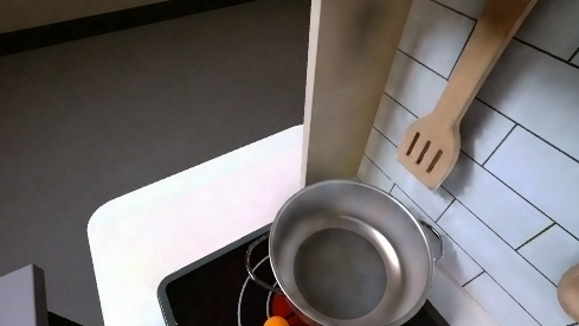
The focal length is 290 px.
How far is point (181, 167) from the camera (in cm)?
105.4
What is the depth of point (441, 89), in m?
0.197
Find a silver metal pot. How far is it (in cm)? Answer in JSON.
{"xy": [359, 269], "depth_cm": 25.6}
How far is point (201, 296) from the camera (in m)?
0.241
